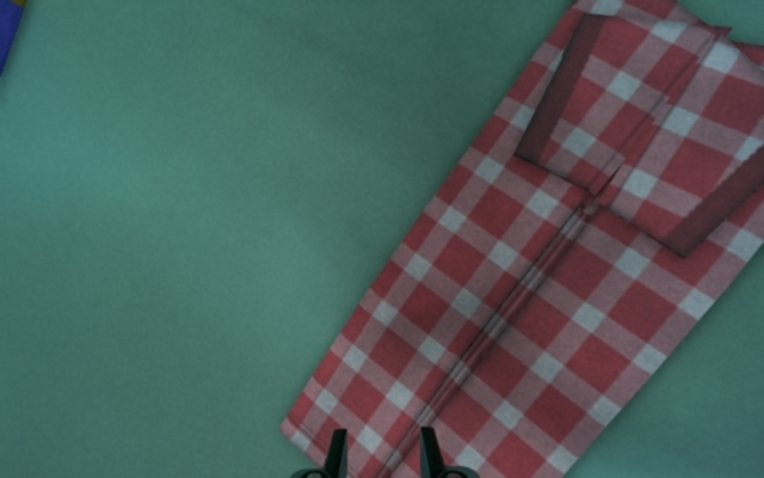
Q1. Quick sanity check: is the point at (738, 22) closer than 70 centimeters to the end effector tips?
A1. yep

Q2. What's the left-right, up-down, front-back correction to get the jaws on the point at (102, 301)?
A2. 26.5 centimeters left, 3.8 centimeters up and 18.2 centimeters forward

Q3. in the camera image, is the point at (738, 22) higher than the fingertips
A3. yep

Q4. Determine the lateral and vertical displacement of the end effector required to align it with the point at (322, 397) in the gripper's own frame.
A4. 4.4 centimeters left and 1.9 centimeters down

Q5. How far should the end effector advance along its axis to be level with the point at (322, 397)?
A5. 10.3 centimeters

